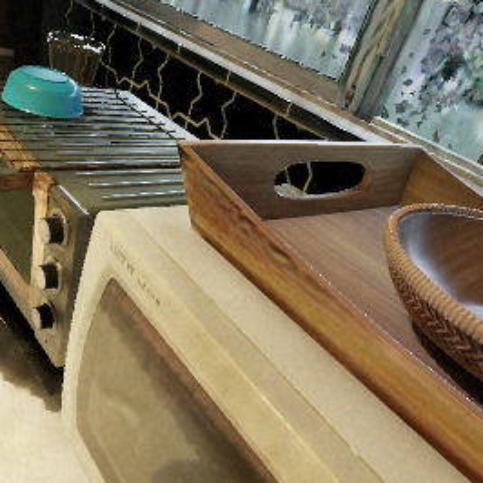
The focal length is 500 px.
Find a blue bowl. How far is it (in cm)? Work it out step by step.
Position in the image: (46, 88)
Endpoints: (7, 82), (81, 101)
Size in pixels = √((81 - 7)² + (101 - 82)²) = 76 px
Actual size ≈ 10.1 cm
Depth = focal length × actual size / size in pixels = 500 × 10.1 / 76 = 66.4 cm
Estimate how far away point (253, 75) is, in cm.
90.1
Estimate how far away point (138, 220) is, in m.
0.41
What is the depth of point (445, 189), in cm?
55.3
